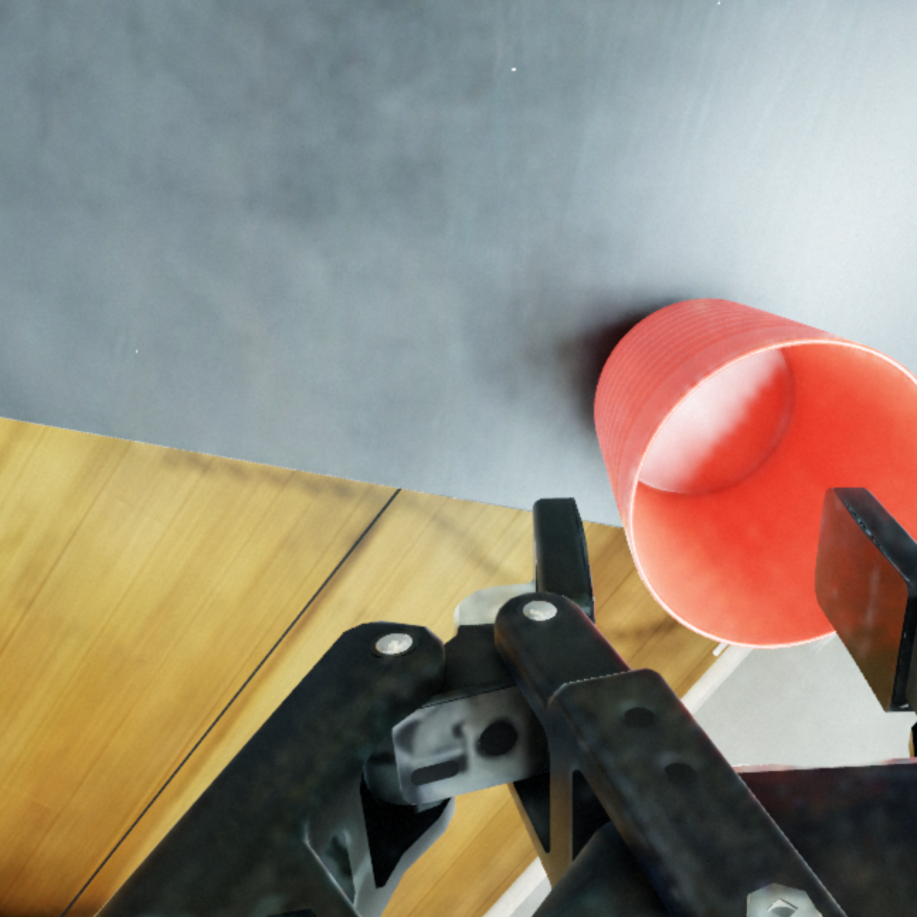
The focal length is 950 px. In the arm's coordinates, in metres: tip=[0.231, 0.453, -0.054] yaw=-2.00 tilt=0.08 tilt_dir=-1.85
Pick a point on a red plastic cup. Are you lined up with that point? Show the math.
Red plastic cup: pixel (737, 499)
Where the gripper would land: (644, 461)
Error right in the image ≈ 0.047 m
Error up in the image ≈ -0.041 m
Image right, in the arm's axes = (cos(yaw), sin(yaw)) = (cos(-2.00), sin(-2.00)) = (-0.416, -0.909)
Image up, in the arm's axes = (-sin(yaw), cos(yaw)) = (0.909, -0.416)
Move = error right × image right + error up × image up = 0.047 × (-0.416, -0.909) + (-0.041) × (0.909, -0.416) = (-0.057, -0.026) m
Goal = tip + move = (0.231, 0.453) + (-0.057, -0.026) = (0.174, 0.427) m
Distance to move = √((-0.057)² + (-0.026)²) = 0.063 m
Lined up (within 0.02 m)? 0.063 ≥ 0.02, so no
